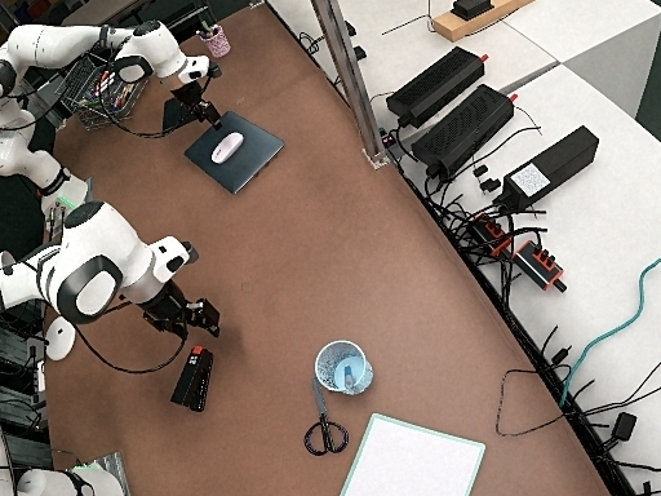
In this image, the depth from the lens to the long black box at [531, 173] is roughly 0.823 metres.
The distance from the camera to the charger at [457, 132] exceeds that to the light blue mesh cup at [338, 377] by 0.132 metres.
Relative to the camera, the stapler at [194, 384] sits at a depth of 0.851 metres.
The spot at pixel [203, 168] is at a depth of 1.215 metres.
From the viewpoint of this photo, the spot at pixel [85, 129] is 1.620 metres away.
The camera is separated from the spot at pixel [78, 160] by 1.515 metres.
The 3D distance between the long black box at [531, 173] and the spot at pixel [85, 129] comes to 1.764 metres.
